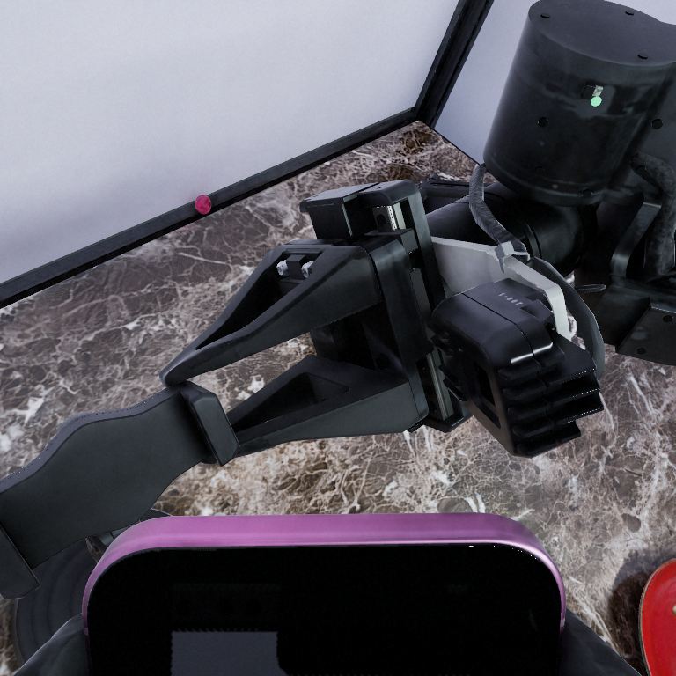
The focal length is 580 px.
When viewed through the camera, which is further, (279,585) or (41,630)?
(41,630)

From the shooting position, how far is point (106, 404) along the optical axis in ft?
1.366

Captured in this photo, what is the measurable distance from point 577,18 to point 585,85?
0.036m

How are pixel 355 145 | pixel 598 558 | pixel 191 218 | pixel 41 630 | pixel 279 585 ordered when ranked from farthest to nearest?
pixel 355 145 > pixel 191 218 > pixel 598 558 > pixel 41 630 > pixel 279 585

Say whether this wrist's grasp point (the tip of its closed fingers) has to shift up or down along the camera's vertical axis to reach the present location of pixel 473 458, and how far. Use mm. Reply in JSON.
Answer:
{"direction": "down", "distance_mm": 50}

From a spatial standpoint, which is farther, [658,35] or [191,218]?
[191,218]

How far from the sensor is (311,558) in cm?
8.2

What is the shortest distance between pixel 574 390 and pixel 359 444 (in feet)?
1.064

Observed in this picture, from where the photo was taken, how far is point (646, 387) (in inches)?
22.89

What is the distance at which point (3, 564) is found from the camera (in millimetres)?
153

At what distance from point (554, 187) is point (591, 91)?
4.0 cm

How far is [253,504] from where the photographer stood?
403mm

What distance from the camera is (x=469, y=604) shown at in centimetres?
8.4

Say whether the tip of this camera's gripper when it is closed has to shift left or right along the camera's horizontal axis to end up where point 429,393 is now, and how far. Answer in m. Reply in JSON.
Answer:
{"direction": "right", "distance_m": 0.039}

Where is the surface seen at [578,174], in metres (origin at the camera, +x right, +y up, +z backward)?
(0.093, 0.063, -0.223)

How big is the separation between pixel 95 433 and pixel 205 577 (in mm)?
106

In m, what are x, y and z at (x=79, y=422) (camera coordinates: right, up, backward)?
(-0.078, -0.026, -0.175)

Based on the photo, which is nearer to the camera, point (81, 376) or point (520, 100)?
point (520, 100)

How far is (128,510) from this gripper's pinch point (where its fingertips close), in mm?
108

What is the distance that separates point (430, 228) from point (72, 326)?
0.323 m

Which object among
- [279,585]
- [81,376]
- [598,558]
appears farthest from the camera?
[598,558]

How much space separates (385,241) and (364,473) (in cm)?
27.6

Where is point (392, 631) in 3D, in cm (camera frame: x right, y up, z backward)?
(0.8, -4.3, -8.5)

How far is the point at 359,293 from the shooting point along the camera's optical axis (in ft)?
0.647

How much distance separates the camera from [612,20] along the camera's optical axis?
8.40 inches

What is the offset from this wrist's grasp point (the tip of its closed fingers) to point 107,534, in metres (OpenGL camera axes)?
(-0.087, -0.027, -0.128)

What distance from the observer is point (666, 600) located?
439 mm
